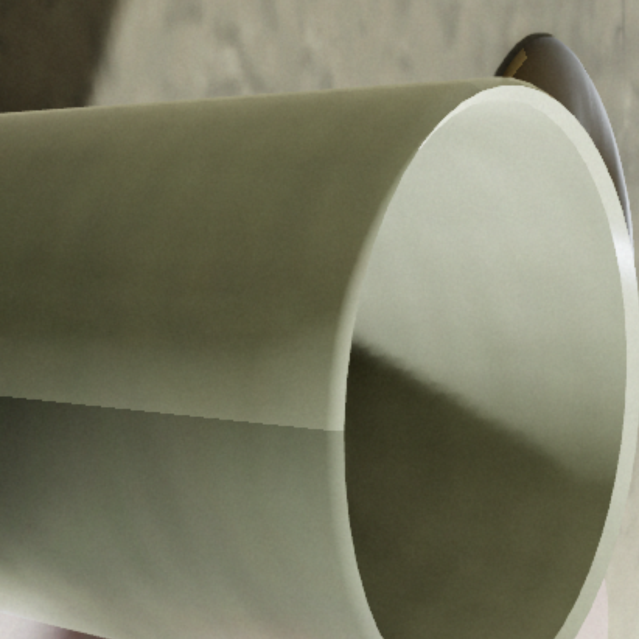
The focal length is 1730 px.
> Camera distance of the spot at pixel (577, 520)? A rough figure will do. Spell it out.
Twenty-three centimetres.
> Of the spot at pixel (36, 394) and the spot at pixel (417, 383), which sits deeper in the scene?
The spot at pixel (417, 383).
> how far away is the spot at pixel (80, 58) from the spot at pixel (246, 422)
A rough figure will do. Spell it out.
Fourteen centimetres.
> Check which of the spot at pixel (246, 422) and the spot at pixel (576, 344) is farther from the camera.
The spot at pixel (576, 344).
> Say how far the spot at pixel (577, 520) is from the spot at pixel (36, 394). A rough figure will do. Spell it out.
Eight centimetres.
